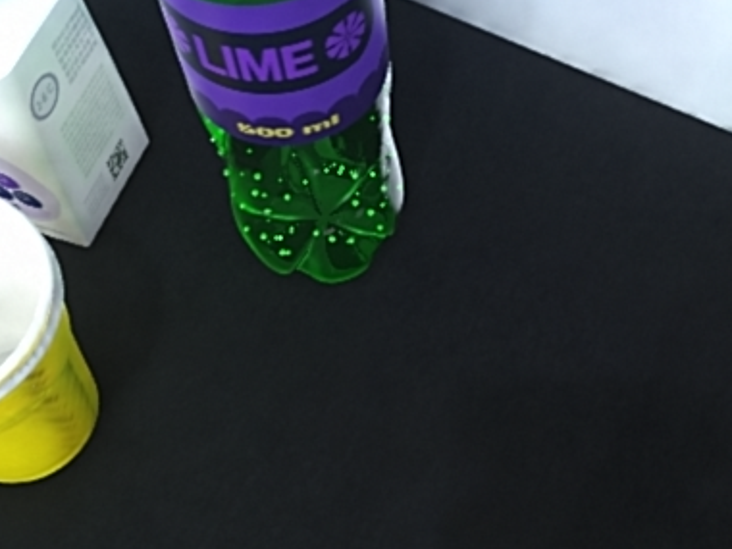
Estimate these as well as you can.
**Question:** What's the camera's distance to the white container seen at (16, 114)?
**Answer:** 382 mm

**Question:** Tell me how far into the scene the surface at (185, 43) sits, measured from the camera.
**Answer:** 320 mm

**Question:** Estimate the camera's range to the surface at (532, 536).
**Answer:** 381 mm

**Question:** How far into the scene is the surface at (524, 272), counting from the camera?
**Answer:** 428 mm

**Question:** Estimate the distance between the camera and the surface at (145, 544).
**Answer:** 392 mm

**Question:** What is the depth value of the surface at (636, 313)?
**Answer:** 416 mm

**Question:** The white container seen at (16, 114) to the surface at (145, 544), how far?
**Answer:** 145 mm

